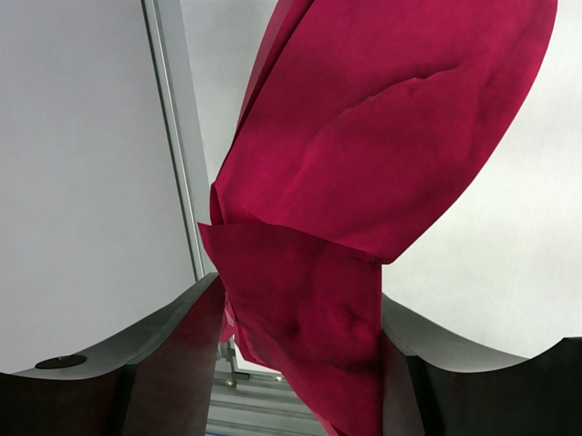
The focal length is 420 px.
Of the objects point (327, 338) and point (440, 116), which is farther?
point (327, 338)

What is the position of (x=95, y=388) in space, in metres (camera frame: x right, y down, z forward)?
(-0.030, 0.026, 0.064)

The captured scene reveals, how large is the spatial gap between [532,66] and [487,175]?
212mm

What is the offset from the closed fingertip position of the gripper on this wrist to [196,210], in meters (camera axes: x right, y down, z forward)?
(-0.084, -0.028, 0.240)

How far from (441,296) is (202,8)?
26.2 centimetres

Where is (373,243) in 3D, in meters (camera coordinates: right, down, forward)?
(0.016, 0.005, 0.080)

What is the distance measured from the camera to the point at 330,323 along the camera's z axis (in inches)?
3.71

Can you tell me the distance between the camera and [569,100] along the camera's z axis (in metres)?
0.243

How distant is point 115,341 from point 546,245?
28.7cm

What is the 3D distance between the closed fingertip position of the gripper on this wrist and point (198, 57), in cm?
19.1

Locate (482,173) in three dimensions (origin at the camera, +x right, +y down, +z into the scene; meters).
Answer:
(0.124, -0.029, 0.272)

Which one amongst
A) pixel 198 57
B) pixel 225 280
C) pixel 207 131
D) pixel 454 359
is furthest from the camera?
pixel 207 131

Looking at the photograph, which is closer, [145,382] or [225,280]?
[145,382]

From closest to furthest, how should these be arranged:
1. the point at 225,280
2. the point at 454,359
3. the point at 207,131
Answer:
the point at 454,359, the point at 225,280, the point at 207,131

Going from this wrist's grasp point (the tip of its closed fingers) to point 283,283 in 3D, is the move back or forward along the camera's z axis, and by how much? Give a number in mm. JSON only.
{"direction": "back", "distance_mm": 47}

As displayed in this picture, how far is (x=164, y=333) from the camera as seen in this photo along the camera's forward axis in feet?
0.309

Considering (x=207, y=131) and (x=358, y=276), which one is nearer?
(x=358, y=276)

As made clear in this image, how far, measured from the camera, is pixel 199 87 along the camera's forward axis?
0.940 feet

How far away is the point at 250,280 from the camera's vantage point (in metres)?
0.107

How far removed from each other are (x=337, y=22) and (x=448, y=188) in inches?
1.89

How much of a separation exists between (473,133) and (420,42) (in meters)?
0.022

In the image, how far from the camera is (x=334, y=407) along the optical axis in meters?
0.113

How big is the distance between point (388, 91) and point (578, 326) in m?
0.314

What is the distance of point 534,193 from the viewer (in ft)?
0.887

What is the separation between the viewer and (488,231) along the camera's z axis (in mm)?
288

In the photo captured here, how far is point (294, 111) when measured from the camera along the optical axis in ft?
0.320

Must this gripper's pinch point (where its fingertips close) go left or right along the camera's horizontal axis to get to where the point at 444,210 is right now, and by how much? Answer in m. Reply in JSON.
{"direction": "right", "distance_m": 0.032}
